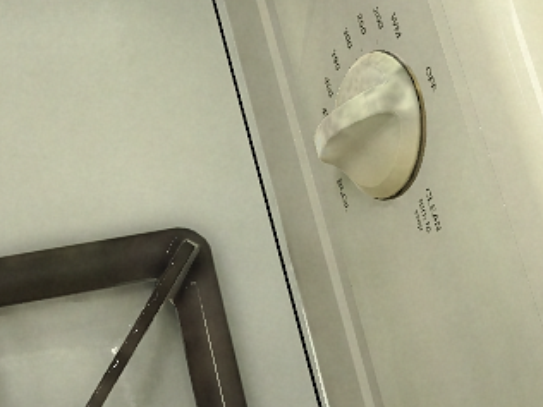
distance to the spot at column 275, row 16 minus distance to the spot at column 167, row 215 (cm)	-13
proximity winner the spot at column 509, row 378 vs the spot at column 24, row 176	spot at column 509, row 378
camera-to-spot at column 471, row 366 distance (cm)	57
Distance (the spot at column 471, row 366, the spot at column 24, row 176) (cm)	29
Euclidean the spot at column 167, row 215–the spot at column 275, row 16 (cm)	16
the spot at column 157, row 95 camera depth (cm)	82
